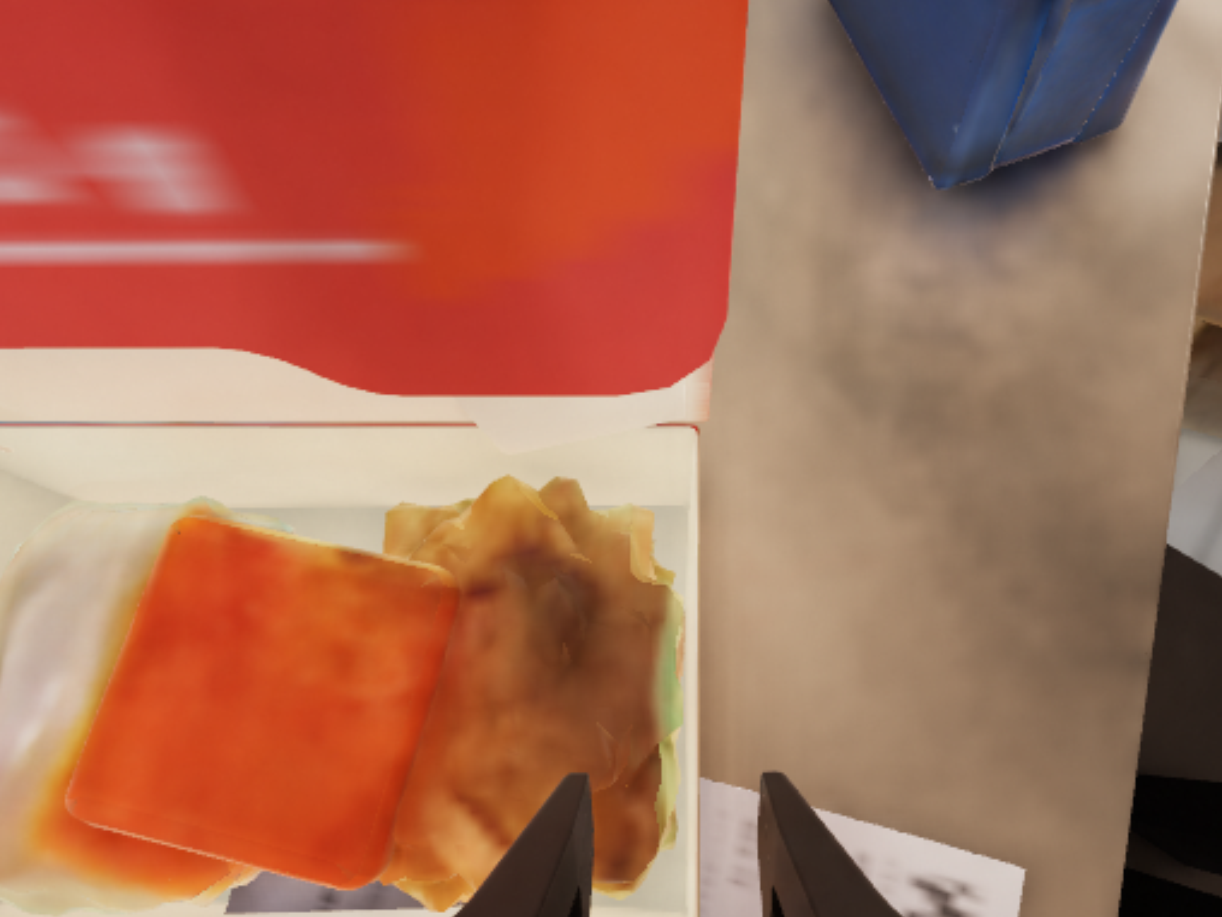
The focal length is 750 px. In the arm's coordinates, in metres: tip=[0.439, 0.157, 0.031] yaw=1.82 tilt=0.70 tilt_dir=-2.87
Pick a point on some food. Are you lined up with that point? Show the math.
Food: pixel (273, 672)
Spot straight below the gripper: (678, 777)
Offset right in the picture ≈ -0.078 m
Offset up in the picture ≈ 0.021 m
Picture right, in the arm's axes = (cos(yaw), sin(yaw)) = (cos(1.82), sin(1.82)) = (-0.247, 0.969)
Picture up, in the arm's axes = (-sin(yaw), cos(yaw)) = (-0.969, -0.247)
Move = offset right × picture right + offset up × picture up = -0.078 × (-0.247, 0.969) + 0.021 × (-0.969, -0.247) = (-0.001, -0.081) m
Goal = tip + move = (0.439, 0.157) + (-0.001, -0.081) = (0.438, 0.076) m
Distance to move = √((-0.001)² + (-0.081)²) = 0.081 m
Lined up (within 0.02 m)? 0.081 ≥ 0.02, so no
